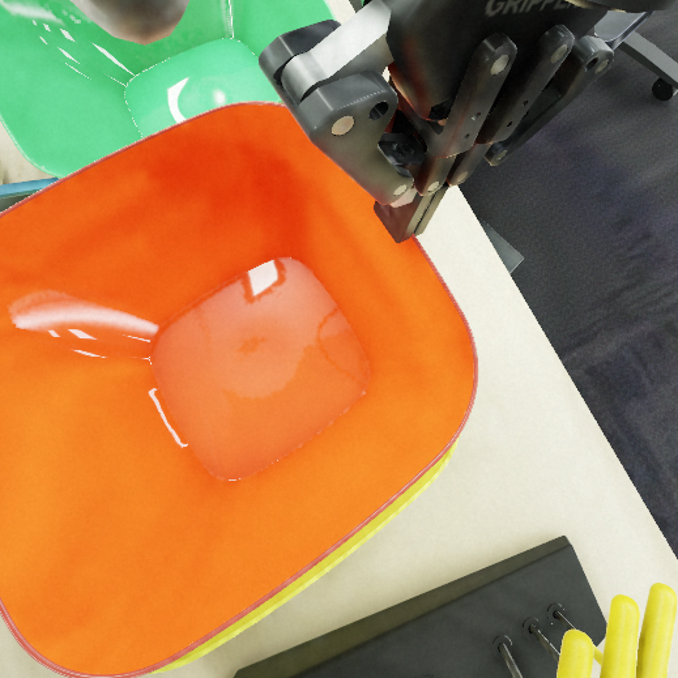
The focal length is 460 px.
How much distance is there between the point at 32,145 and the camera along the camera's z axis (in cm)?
29.3

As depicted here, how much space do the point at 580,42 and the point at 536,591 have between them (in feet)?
0.871

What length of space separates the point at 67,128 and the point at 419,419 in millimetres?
293

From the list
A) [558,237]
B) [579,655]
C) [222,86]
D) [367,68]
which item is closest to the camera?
[367,68]

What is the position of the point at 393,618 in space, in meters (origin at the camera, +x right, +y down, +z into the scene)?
(0.037, 0.142, 0.264)

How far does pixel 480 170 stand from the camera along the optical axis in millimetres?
1238

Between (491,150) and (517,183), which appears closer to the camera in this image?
(491,150)

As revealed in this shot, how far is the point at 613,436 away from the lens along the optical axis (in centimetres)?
105.6

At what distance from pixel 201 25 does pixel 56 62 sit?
0.338ft

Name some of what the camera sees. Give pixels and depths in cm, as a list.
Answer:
- red bowl (229, 450): 28.0 cm

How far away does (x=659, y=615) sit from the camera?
162 mm

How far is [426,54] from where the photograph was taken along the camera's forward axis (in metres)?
0.099

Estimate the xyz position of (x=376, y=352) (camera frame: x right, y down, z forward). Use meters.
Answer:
(0.028, 0.004, 0.265)

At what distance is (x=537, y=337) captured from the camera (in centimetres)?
29.4

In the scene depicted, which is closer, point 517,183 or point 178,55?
point 178,55

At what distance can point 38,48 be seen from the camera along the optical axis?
346 millimetres

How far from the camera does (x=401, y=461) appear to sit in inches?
8.07

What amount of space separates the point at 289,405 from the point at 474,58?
0.210m
